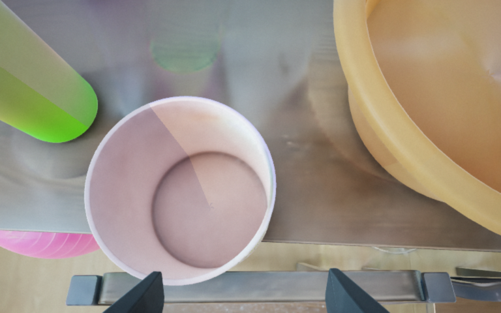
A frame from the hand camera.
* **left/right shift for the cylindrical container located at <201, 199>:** left: 4.3cm
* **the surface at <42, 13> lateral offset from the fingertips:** left: 23.0cm
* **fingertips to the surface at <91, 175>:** 10.3cm
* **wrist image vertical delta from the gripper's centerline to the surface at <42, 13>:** up: 10.1cm
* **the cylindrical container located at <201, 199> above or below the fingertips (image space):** above
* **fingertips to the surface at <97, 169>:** left: 8.1cm; up: 1.3cm; forward: 6.7cm
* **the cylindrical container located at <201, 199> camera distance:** 28.1cm
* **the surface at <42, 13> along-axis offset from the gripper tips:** 29.0cm
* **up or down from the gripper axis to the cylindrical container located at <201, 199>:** down
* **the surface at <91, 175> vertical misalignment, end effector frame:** up: 1.2cm
